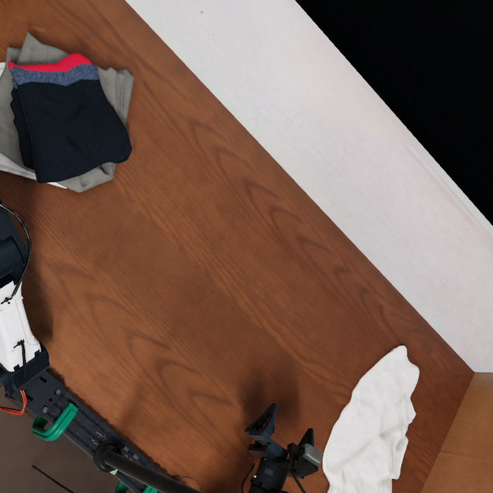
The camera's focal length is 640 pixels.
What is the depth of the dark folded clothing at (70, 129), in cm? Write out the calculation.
True size ~ 22.4 cm
Edges: (51, 63), (83, 174)
Apparent size = sqrt((83 - 51)**2 + (174 - 63)**2) = 116 px
Distance from the camera = focal length * true size / apparent size = 640 * 22.4 / 116 = 123.6 cm
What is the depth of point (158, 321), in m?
1.367
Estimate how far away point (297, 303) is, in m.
1.553
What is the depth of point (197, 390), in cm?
137.9
